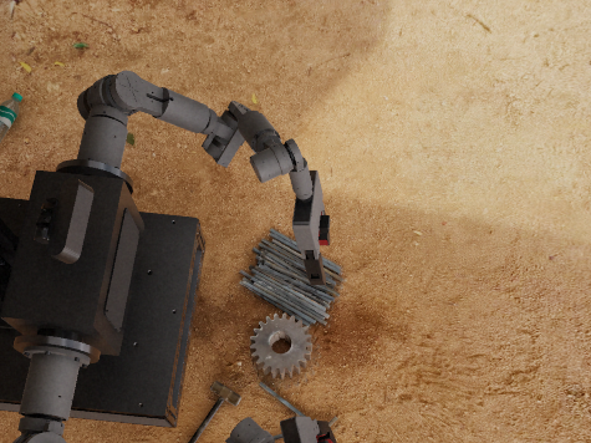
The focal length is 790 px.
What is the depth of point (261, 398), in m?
2.292
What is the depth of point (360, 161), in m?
2.568
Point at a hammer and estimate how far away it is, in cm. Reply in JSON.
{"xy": [228, 396], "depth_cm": 225.2}
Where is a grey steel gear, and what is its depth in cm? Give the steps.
Pixel: (285, 361)
Edges: (248, 346), (312, 346)
Apparent span = 312 - 248 = 64 px
True span ≈ 18.1 cm
Distance = focal length * true span / apparent span = 790 * 18.1 / 64 = 223.4 cm
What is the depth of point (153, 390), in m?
1.886
